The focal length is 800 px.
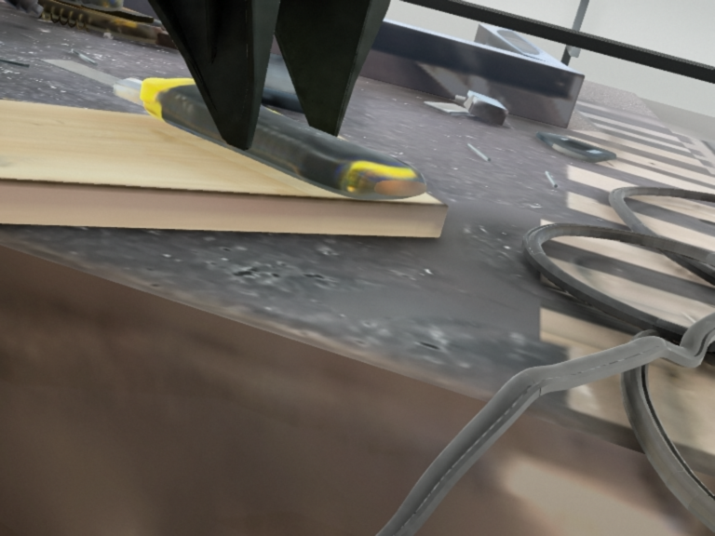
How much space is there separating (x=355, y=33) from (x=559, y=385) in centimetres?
19.6

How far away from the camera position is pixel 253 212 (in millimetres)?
311

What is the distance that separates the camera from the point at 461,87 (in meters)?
0.767

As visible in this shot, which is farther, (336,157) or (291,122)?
(291,122)

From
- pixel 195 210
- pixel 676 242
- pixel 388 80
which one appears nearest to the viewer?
pixel 195 210

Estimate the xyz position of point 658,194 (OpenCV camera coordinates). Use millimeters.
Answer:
(214, -53, 568)

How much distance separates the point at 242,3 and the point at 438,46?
0.488m

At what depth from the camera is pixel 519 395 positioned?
0.223 m

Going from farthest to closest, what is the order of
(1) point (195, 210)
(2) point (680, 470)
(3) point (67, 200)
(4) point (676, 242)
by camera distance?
(4) point (676, 242) → (1) point (195, 210) → (3) point (67, 200) → (2) point (680, 470)

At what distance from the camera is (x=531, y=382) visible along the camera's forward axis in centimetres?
22.5

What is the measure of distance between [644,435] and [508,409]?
4.0 cm

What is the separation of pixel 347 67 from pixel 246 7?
0.083m

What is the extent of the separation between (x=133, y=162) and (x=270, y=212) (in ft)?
0.184

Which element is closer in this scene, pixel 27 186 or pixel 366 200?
pixel 27 186

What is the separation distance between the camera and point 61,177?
0.901ft

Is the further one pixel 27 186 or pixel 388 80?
pixel 388 80

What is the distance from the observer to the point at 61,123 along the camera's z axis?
0.334 m

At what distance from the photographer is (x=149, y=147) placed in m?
0.332

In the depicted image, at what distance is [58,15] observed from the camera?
0.644 m

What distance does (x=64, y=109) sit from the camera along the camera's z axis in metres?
0.354

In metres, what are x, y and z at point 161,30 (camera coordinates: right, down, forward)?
(-0.161, -0.195, 0.653)

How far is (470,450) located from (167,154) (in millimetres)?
182

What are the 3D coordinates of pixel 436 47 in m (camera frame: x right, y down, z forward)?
(0.075, -0.209, 0.757)
